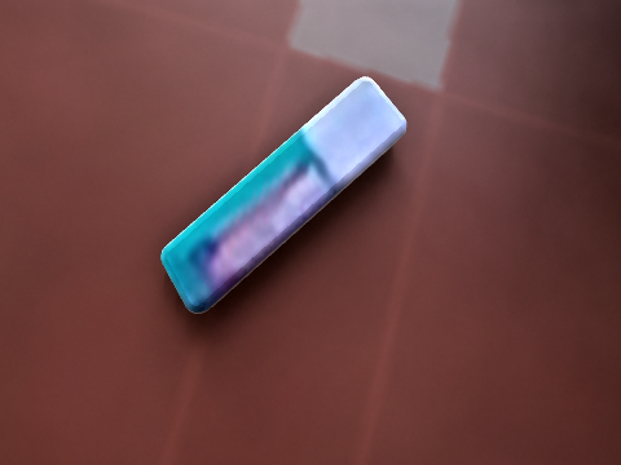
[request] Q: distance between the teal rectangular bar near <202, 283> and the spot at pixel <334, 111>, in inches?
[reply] Straight line: 3.0in.
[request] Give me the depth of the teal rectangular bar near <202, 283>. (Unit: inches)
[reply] That's 3.5in.
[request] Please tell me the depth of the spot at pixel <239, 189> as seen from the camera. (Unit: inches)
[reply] 3.7in or so.
